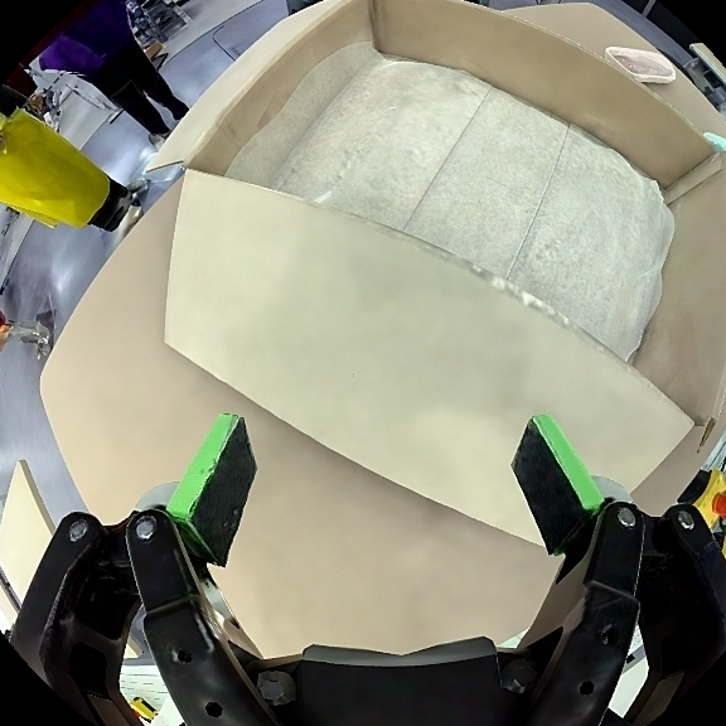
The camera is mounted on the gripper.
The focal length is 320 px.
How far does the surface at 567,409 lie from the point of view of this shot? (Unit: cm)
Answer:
About 13.3 centimeters.
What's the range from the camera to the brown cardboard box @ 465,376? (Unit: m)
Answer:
About 0.145 meters.
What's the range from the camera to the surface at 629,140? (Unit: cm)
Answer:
About 17.1 centimeters.
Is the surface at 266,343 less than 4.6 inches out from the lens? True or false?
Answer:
False.
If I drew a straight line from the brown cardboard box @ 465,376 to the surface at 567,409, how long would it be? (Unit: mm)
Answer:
About 57 millimeters.
